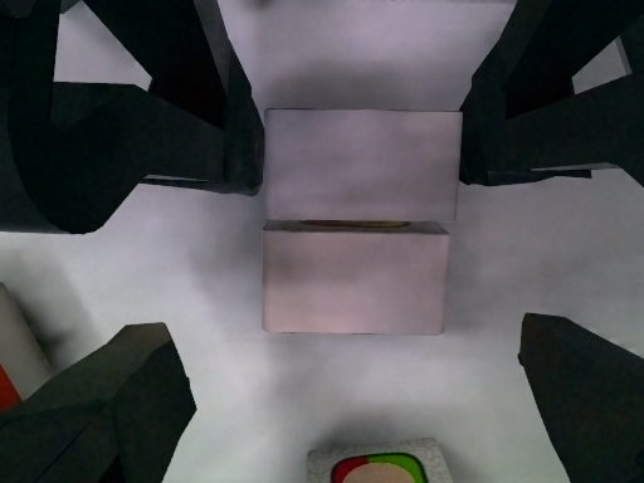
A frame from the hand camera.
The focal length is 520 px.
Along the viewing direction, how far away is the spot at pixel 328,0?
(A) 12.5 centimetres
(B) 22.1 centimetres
(A) 12.5 centimetres

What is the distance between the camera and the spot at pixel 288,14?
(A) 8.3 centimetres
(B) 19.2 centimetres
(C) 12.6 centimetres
(C) 12.6 centimetres

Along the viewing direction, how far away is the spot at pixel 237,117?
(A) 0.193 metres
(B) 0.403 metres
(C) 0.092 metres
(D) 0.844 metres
(C) 0.092 metres

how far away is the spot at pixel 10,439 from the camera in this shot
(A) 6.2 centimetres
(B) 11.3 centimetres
(A) 6.2 centimetres

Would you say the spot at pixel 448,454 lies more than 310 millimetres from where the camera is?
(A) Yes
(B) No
(B) No

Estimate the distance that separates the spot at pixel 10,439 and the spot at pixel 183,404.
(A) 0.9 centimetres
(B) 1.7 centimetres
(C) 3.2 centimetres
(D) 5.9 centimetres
(C) 3.2 centimetres

